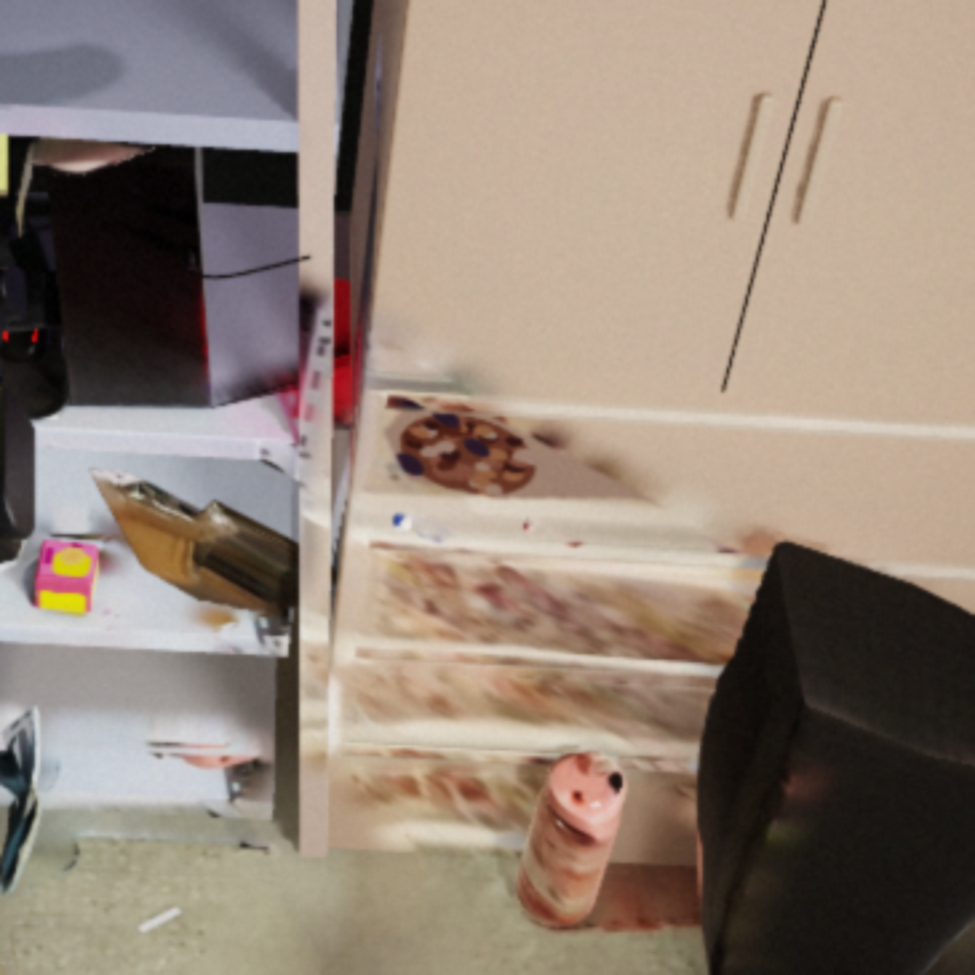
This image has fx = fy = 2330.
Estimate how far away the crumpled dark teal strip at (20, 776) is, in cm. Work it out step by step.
Real span ≈ 24.1 cm
Opposite edges: (14, 889), (24, 710)
Apparent span = √((24 − 14)² + (889 − 710)²) = 179 px
Distance = focal length × real span ÷ apparent span = 2330 × 24.1 ÷ 179 = 313.7 cm
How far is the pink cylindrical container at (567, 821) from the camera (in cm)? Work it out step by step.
Real span ≈ 11.3 cm
Opposite edges: (529, 825), (611, 848)
Apparent span = √((611 − 529)² + (848 − 825)²) = 85 px
Distance = focal length × real span ÷ apparent span = 2330 × 11.3 ÷ 85 = 309.8 cm
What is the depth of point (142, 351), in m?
2.667
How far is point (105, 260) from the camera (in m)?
2.562
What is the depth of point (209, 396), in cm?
272.6
